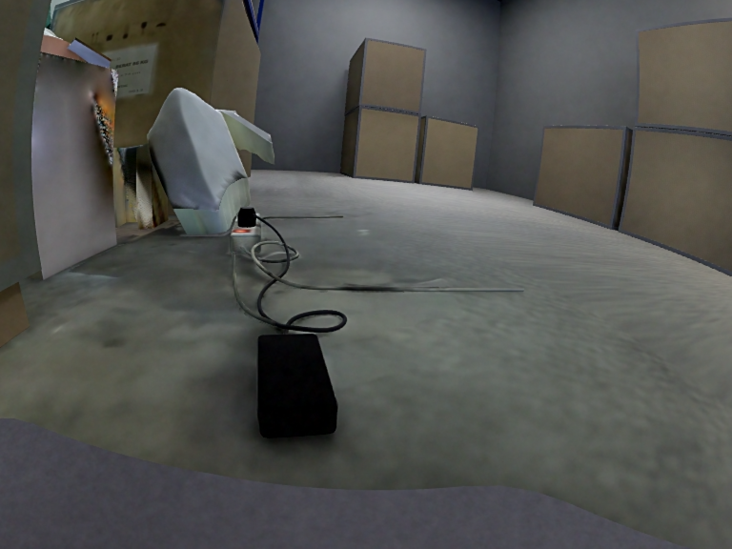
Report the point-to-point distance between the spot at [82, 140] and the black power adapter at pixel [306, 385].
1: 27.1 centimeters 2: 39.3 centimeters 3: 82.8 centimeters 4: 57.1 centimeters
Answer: 4
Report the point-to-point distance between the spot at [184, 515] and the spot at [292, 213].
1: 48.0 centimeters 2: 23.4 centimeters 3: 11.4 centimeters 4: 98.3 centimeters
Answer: 4
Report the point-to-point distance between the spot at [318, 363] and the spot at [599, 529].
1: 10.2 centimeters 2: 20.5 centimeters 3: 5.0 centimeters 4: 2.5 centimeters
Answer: 2
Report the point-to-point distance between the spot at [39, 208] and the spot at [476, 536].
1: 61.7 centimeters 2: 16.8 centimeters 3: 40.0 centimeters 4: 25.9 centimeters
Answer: 1
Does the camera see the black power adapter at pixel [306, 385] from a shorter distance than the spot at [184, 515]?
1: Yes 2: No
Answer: 2
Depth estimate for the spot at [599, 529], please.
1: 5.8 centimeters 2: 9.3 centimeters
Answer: 2
